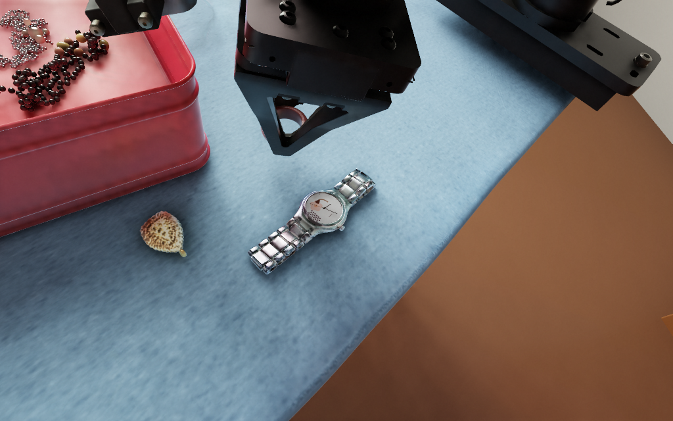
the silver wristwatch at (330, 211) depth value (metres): 0.240
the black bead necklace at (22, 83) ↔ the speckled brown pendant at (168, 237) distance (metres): 0.131
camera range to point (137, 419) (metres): 0.175
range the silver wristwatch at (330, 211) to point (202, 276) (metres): 0.084
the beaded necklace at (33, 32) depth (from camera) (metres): 0.269
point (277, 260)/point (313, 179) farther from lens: point (313, 179)
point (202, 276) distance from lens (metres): 0.213
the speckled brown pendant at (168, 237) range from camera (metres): 0.214
